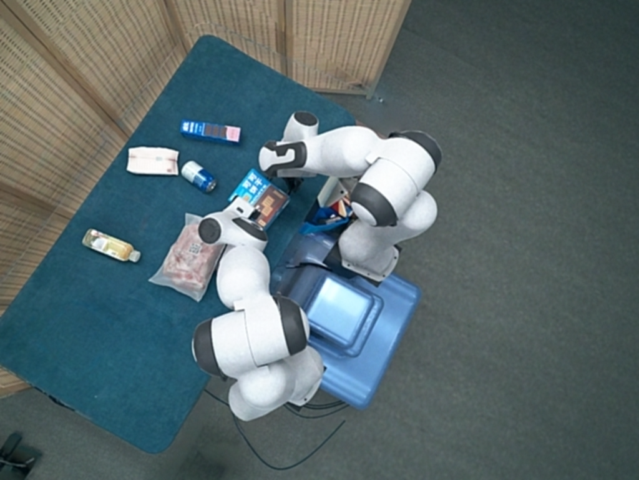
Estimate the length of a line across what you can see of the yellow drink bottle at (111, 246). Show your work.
Actual size ≈ 15.8 cm
Edge pixels: (84, 235), (130, 254)
Size in pixels = √((130 − 84)² + (254 − 235)²) = 50 px
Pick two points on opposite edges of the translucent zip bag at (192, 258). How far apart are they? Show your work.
Actual size ≈ 16.1 cm
Edge pixels: (171, 246), (213, 270)
Size in pixels = √((213 − 171)² + (270 − 246)²) = 48 px
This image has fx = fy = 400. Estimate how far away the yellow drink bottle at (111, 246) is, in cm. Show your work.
Distance = focal length × actual size ÷ size in pixels = 400 × 15.8 ÷ 50 = 126.4 cm
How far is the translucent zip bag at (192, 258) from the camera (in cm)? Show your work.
Distance = focal length × actual size ÷ size in pixels = 400 × 16.1 ÷ 48 = 134.2 cm
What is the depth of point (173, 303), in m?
1.38
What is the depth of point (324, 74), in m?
2.15
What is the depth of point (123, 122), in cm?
191.5
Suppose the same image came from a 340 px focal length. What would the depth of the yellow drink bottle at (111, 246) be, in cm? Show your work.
Distance = focal length × actual size ÷ size in pixels = 340 × 15.8 ÷ 50 = 107.4 cm
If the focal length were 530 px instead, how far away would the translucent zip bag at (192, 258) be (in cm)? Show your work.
Distance = focal length × actual size ÷ size in pixels = 530 × 16.1 ÷ 48 = 177.8 cm
